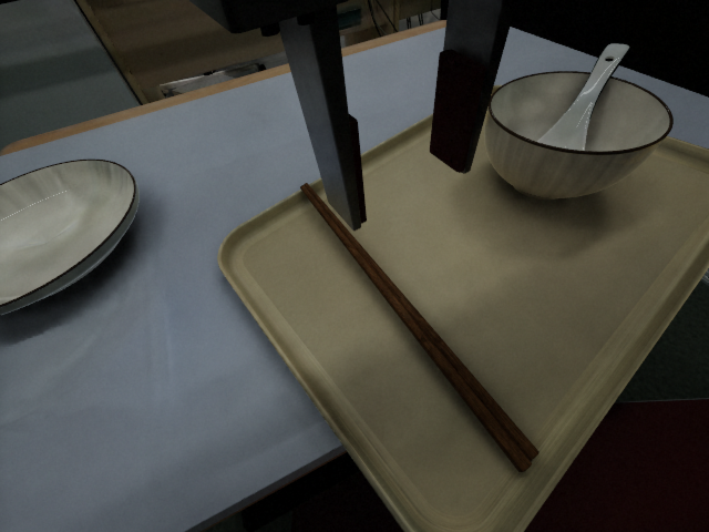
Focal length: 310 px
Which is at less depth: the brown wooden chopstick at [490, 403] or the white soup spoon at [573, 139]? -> The brown wooden chopstick is nearer.
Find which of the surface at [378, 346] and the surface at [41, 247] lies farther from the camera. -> The surface at [41, 247] is further away.
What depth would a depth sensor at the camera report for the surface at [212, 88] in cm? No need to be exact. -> 53cm.
